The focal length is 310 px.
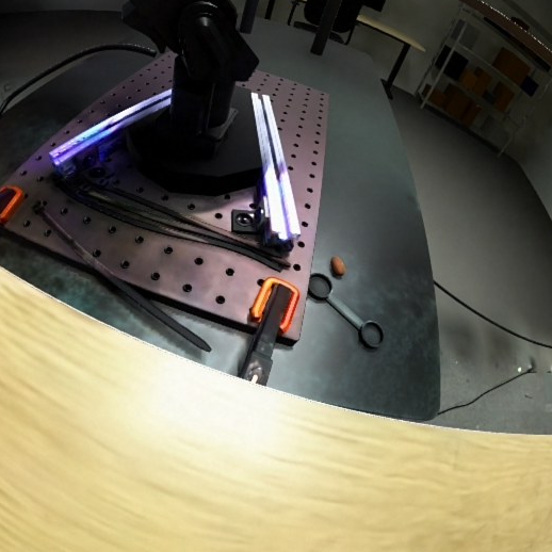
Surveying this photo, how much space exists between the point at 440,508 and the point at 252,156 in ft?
0.967

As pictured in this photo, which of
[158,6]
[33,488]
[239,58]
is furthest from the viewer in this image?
[239,58]

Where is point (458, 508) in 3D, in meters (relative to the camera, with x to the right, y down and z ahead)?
(0.081, 0.100, 0.091)

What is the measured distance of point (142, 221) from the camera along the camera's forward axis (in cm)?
23.1

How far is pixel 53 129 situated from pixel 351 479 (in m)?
0.424

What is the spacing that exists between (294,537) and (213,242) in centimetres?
20.9

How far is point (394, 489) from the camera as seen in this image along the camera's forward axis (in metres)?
0.091

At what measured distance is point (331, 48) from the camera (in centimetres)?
75.0

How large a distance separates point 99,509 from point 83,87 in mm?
497

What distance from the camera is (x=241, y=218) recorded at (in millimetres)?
254

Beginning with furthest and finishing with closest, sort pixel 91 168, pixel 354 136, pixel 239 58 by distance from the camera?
1. pixel 354 136
2. pixel 91 168
3. pixel 239 58

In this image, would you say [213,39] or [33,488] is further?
[213,39]

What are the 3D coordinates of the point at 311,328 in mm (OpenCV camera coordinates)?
(29, 42, 245)

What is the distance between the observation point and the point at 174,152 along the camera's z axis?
250mm

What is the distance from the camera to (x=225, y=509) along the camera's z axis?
0.074 metres

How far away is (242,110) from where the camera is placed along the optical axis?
32.0 cm

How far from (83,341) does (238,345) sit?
0.141 metres

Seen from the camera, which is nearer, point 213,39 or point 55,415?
point 55,415

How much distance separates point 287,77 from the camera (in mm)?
505

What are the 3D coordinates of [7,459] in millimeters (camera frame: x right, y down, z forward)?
(-78, 60, 57)

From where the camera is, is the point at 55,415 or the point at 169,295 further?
the point at 169,295

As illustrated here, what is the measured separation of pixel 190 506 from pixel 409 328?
0.253m

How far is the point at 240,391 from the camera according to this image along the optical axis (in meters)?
0.096
